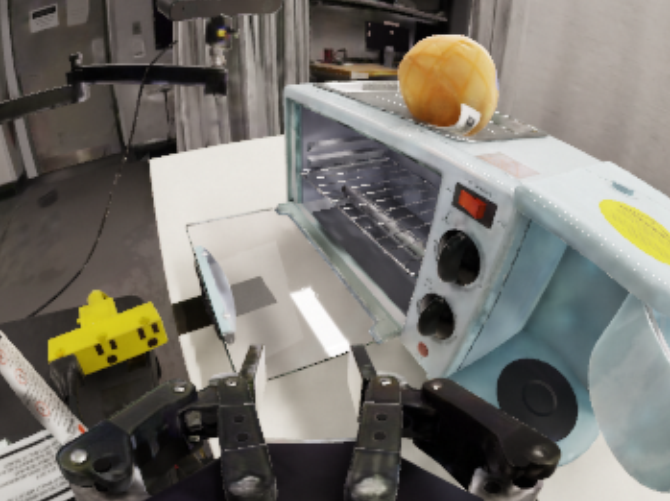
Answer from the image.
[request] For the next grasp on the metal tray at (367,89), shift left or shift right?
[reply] Right
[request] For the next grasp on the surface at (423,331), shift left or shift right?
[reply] Right
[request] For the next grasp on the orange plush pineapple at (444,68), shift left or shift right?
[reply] Right
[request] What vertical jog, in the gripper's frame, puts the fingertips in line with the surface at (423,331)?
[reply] 0.010 meters down
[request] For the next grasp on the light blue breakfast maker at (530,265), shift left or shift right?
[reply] Right
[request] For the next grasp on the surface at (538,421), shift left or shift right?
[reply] Right
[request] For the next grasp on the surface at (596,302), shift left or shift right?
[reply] Right
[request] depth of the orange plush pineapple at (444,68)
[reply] Around 0.197 meters
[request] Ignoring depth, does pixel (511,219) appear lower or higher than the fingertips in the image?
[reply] Higher
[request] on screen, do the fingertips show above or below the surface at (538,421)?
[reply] Above
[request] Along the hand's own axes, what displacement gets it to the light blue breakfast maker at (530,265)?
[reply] 0.153 meters to the right, 0.040 meters up, 0.036 meters forward
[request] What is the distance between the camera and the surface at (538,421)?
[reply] Around 0.195 meters
